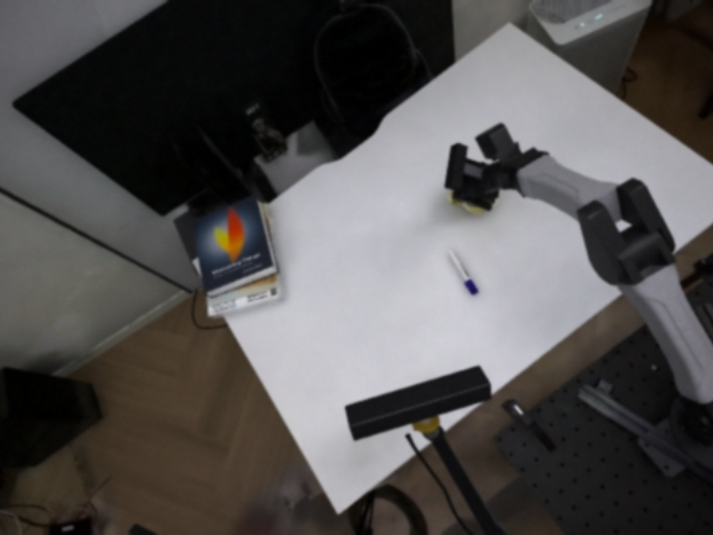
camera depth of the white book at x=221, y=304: 125 centimetres.
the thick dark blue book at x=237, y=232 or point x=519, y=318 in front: Point x=519, y=318.
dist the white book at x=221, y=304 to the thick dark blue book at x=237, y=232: 20 centimetres.
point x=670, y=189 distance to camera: 110 centimetres.
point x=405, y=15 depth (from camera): 150 centimetres.
